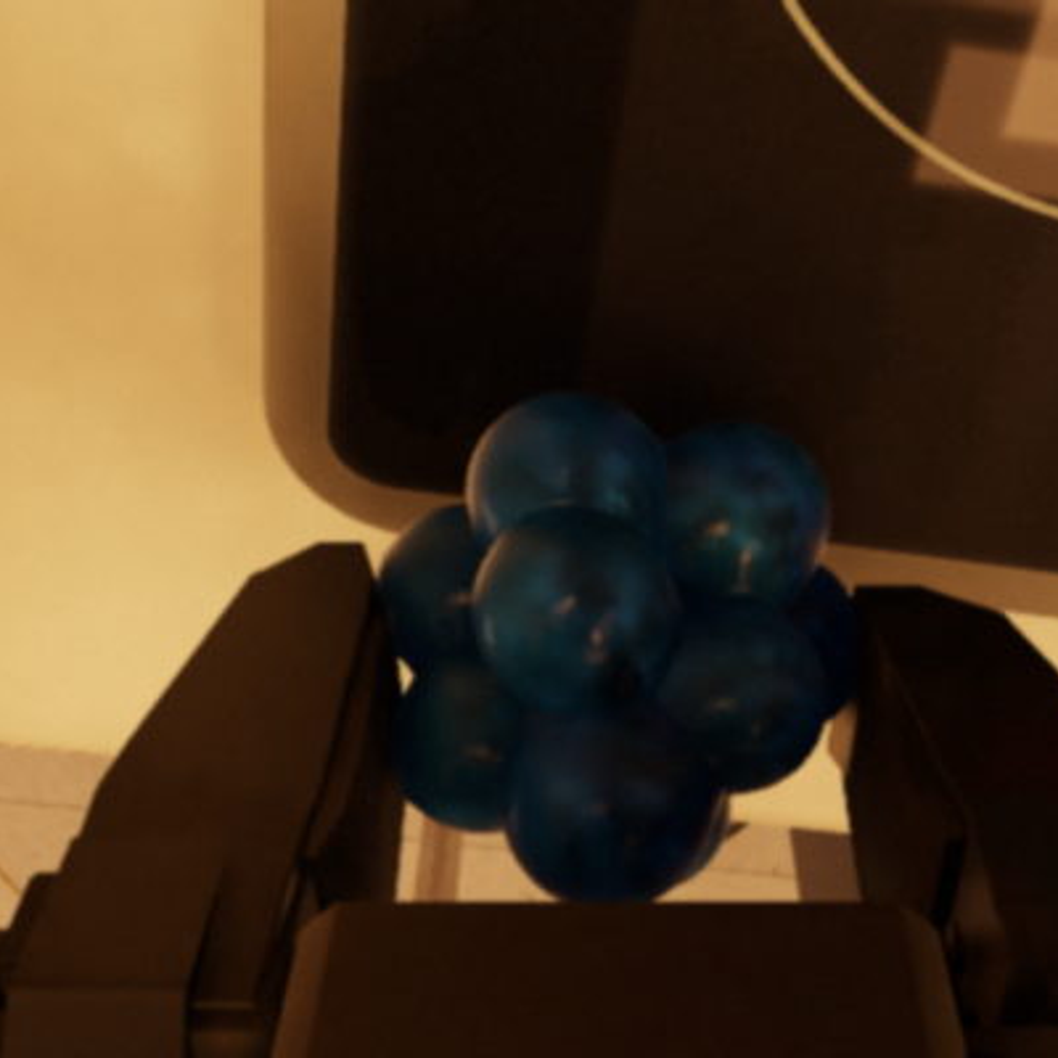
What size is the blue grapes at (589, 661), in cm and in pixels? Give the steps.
Real span: about 4.4 cm
Edges: (448, 827), (785, 433)
Apparent span = sqrt((785 - 448)^2 + (827 - 433)^2) = 518 px
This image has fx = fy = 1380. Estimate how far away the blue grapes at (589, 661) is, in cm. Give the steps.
Distance = focal length * real span / apparent span = 1380 * 4.4 / 518 = 11.7 cm
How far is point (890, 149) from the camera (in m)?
0.131
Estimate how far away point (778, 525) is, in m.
0.115
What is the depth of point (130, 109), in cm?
13.1
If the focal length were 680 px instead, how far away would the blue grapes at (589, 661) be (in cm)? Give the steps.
Distance = focal length * real span / apparent span = 680 * 4.4 / 518 = 5.8 cm
